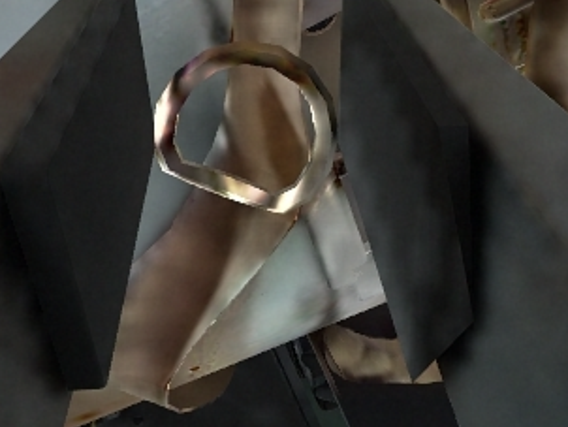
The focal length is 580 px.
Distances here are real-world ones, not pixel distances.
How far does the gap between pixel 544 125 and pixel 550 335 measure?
0.014 meters

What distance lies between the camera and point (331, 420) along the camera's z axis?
107.9 centimetres

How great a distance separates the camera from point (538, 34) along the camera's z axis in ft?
0.403

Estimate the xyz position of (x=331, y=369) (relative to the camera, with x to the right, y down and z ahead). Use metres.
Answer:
(0.019, 0.060, 0.243)

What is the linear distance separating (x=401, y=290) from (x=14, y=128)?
0.034 metres

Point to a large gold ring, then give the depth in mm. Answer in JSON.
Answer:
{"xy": [207, 179], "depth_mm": 82}

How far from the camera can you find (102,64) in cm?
5.2

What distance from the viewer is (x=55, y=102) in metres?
0.044

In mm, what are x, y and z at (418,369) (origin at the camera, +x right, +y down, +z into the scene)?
(11, 12, 51)

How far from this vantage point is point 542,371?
34 mm

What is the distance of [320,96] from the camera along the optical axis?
79 mm

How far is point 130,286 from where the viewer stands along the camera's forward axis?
13.8cm

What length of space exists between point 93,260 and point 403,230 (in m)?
0.026

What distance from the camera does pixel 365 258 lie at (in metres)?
0.140
